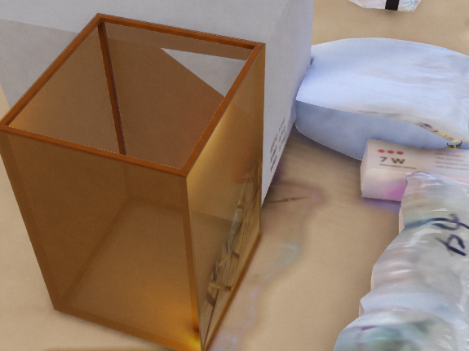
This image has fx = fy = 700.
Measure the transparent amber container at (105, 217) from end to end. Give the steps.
Real size ≈ 24.2 cm
Endpoints: (99, 324), (154, 22)
Apparent size = sqrt((154 - 99)^2 + (324 - 22)^2) = 307 px
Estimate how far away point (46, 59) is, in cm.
60.4
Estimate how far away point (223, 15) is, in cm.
55.6
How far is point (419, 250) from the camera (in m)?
0.54
